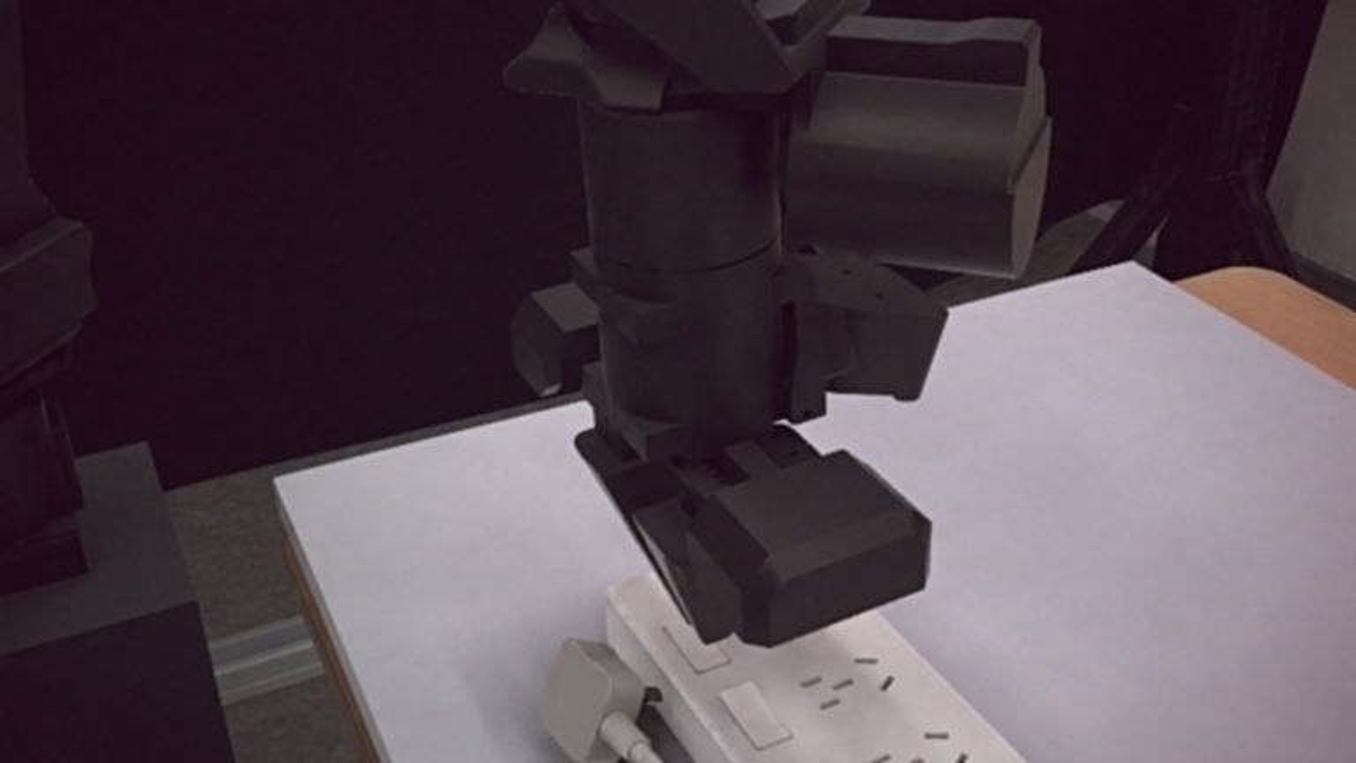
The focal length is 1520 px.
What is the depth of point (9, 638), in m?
0.610
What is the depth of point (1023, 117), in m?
0.388
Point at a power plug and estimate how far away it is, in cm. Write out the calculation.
Location: (597, 717)
Edge pixels: (540, 700), (662, 700)
Span in the image = 662 − 540 = 122 px
Physical span ≈ 4.4 cm
Depth = focal length × physical span ÷ span in the image = 1520 × 4.4 ÷ 122 = 54.8 cm
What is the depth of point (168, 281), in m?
1.692
